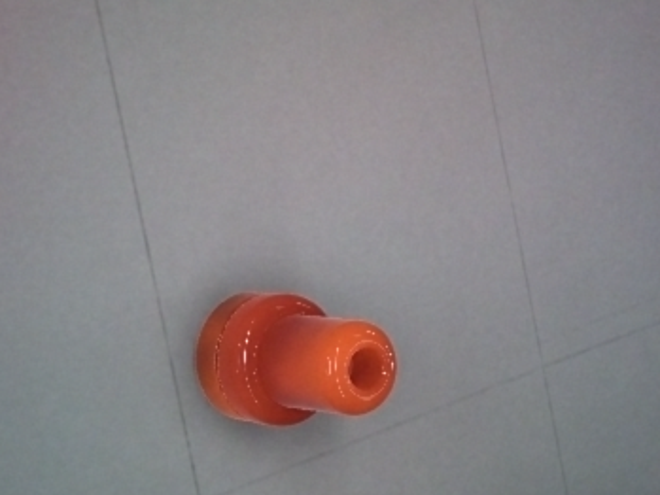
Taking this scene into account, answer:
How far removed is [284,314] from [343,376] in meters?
0.025

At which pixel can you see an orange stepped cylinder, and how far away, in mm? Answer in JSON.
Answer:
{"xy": [288, 382], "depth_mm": 448}

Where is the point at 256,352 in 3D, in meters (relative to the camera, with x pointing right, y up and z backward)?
(-0.014, -0.020, -0.455)

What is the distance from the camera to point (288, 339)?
450 mm

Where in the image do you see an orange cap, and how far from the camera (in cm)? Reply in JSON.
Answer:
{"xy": [203, 350], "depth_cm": 46.3}

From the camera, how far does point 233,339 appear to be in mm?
456

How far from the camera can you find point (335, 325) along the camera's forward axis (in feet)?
1.455

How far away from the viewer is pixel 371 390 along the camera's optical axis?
44.4 cm

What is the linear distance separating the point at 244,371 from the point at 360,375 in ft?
0.073

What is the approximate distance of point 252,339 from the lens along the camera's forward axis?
455 millimetres

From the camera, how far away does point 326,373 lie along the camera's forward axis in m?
0.439

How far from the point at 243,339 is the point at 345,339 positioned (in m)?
0.024

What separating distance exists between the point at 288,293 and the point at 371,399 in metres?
0.031

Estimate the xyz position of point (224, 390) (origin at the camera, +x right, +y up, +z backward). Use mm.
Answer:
(-20, -27, -459)

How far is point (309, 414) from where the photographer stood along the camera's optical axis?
0.464 metres

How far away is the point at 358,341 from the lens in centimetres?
44.1
